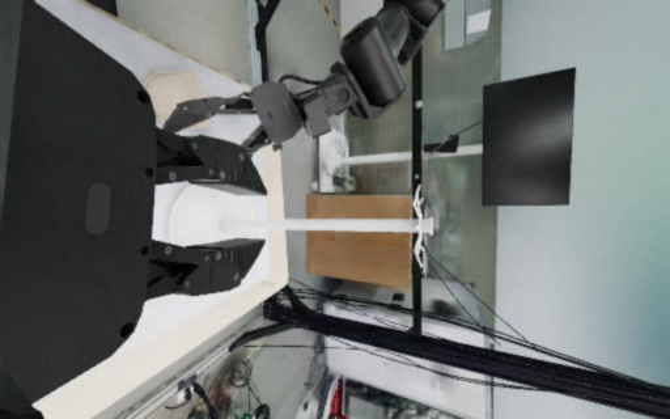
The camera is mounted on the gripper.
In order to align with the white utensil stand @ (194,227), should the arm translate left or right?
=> left
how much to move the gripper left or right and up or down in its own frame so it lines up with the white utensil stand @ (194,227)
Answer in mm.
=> 212 mm left, 15 mm down
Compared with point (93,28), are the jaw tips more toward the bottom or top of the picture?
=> bottom
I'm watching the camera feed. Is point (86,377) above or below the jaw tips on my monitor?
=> below
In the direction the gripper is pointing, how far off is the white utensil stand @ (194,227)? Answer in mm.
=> 216 mm
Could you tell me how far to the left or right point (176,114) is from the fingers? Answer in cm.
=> 14.3 cm left
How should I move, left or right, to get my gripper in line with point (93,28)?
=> left
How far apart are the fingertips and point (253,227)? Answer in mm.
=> 253 mm
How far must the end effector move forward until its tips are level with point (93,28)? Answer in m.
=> 0.077 m
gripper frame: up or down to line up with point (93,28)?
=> up
